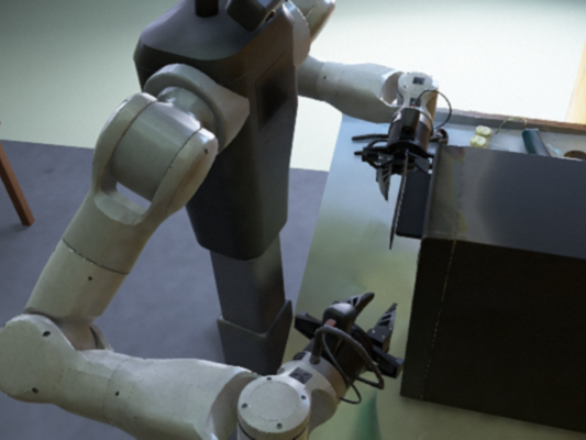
Distance of pixel <244, 168> from the lens?
about 0.959 m
Tell me if pixel <446, 289> is nearer to the camera than 0.6 m.
no
Find out if pixel <98, 279> is farther than 2 m from the camera
no
Find the distance between pixel <47, 326> and the camera.
about 0.797 m
What's the z-distance of pixel <235, 89> from the camera?
about 0.865 m
